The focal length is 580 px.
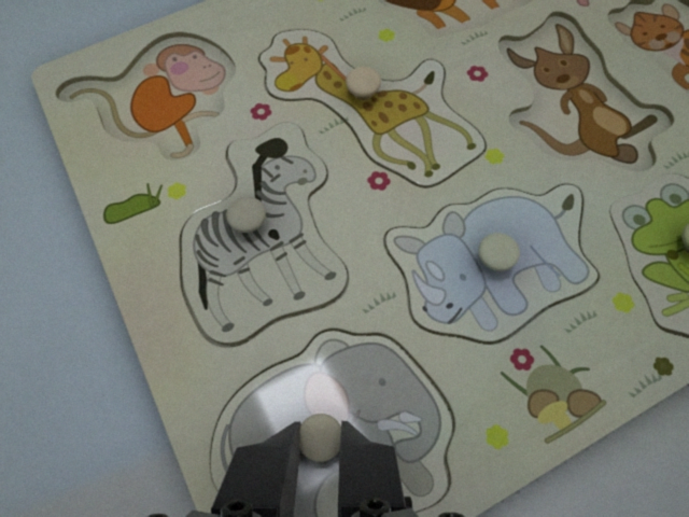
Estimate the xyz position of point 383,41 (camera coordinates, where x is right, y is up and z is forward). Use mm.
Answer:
(16, 86, 232)

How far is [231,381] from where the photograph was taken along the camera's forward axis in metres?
0.18

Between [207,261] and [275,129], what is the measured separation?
5.6 centimetres

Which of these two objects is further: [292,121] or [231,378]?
[292,121]

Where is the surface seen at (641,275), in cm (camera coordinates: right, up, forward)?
(9.6, -0.5, 18.9)

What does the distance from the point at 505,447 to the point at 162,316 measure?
0.11 m

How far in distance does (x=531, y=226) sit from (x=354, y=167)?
0.06 metres

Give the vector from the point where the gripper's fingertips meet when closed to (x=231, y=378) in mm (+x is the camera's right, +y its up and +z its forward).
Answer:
(-27, 13, 8)

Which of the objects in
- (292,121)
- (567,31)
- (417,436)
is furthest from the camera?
(567,31)

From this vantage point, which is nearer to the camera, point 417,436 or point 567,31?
point 417,436

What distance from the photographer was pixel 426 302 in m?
0.19

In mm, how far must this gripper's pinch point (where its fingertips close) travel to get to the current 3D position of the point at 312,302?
40

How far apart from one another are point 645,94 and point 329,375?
15.8cm

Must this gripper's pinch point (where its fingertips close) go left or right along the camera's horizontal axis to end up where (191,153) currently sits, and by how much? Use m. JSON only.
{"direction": "left", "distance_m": 0.050}

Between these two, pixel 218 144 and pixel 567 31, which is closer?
pixel 218 144

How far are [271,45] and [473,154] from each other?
0.299ft

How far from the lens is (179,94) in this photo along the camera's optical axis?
0.741 ft

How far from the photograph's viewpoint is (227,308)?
18.6cm

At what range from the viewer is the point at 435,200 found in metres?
0.20

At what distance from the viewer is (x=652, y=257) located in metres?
0.19

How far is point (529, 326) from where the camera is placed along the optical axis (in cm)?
18.3

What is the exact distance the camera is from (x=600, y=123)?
8.57 inches

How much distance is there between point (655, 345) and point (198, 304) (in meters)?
0.14

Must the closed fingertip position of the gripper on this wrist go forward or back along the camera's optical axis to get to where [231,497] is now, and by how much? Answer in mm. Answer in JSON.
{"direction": "back", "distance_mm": 58}

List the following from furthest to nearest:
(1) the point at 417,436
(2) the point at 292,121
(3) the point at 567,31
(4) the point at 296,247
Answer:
(3) the point at 567,31 > (2) the point at 292,121 > (4) the point at 296,247 > (1) the point at 417,436

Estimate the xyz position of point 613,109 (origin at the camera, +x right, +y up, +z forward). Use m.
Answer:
(0.101, 0.056, 0.220)

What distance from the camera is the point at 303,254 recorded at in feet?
0.64
